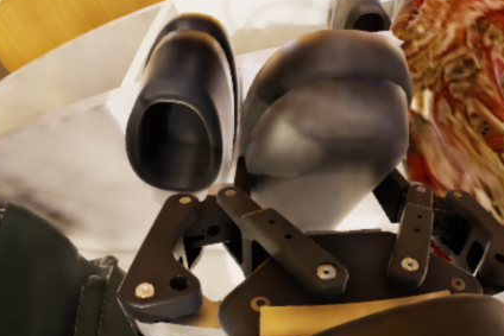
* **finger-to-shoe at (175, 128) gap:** 112 mm
